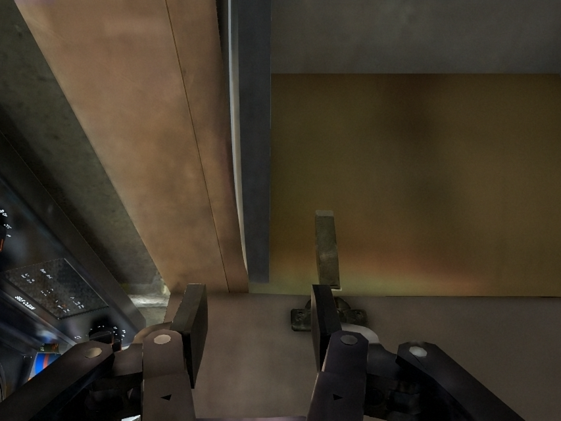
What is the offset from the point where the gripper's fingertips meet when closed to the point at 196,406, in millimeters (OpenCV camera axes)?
(-47, 91, 105)

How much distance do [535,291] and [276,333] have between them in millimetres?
224

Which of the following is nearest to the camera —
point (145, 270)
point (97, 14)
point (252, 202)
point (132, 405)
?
point (132, 405)

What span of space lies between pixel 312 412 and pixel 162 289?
105.7 cm

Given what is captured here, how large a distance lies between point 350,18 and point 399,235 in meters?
0.234

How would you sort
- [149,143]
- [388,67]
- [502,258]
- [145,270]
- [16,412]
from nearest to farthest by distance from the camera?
[16,412] < [149,143] < [502,258] < [388,67] < [145,270]

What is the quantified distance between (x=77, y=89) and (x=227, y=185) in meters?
0.087

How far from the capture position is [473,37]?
1.551 ft

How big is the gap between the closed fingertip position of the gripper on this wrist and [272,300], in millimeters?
184

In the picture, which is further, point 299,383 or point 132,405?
point 299,383

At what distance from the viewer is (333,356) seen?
12.0 cm

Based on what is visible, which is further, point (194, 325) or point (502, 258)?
point (502, 258)

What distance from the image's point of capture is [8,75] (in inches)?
20.03

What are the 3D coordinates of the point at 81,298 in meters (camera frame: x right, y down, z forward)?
(-0.387, 0.172, 0.820)

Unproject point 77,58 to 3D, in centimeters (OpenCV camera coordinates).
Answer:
(-7.7, -5.7, 15.9)

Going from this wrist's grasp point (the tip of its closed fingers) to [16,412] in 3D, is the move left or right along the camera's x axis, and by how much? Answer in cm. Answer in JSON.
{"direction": "left", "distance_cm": 5.3}

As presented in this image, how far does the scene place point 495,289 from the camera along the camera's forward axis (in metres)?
0.367

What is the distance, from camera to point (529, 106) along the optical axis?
486 millimetres

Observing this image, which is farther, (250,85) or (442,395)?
(250,85)

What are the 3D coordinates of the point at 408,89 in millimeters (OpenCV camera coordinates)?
(148, -141, 498)

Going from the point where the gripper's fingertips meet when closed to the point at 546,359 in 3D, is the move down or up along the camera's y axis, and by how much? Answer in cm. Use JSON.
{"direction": "down", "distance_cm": 7.1}

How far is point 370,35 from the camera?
1.538 ft

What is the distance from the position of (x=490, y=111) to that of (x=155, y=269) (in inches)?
30.27

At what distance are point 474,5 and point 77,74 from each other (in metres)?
0.422

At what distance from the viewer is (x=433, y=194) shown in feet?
1.375

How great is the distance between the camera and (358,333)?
0.431ft

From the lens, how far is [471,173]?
1.424 ft
